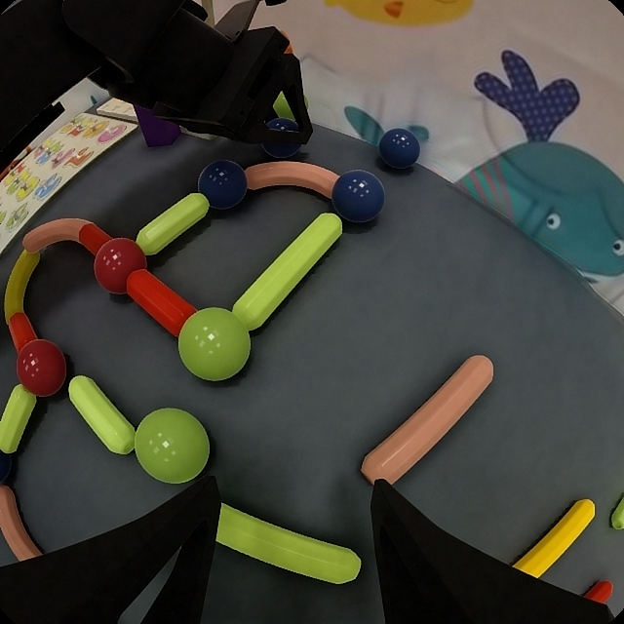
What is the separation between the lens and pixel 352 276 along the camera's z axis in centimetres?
17.7

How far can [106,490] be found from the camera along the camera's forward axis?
0.116m

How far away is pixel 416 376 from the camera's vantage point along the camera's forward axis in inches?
5.92

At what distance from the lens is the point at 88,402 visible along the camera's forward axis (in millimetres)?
121

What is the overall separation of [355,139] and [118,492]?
12.82 inches

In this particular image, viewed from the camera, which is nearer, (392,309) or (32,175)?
(392,309)

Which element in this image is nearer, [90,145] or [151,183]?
[151,183]

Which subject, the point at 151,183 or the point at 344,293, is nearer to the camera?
the point at 344,293

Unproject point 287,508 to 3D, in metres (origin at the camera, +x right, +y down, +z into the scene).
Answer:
(-0.012, 0.094, 0.120)

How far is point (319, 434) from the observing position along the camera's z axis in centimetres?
13.7

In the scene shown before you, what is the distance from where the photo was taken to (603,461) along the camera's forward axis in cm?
11.9

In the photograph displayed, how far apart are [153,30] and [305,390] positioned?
19.2cm

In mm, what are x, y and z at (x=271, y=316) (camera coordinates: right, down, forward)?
(-23, 2, 165)

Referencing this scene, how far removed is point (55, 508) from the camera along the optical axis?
0.104m

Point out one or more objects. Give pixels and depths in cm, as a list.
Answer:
- red stick (159, 297): 14.0 cm
- pink stick (473, 376): 13.2 cm

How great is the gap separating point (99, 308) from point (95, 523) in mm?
137

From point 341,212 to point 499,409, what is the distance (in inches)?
6.06

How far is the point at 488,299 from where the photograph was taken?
17.3 cm
